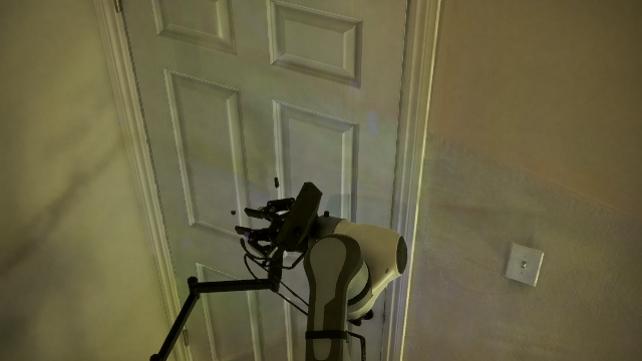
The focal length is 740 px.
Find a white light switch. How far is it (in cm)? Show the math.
Pixel: (525, 252)
Edge pixels: (508, 260), (539, 268)
Apparent size = √((539 − 508)² + (268 − 260)²) = 32 px
True size ≈ 7.8 cm
Distance = focal length × true size ÷ apparent size = 740 × 7.8 ÷ 32 = 180.4 cm
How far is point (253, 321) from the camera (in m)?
2.656
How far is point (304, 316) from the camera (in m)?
2.485
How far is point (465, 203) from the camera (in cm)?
186.9
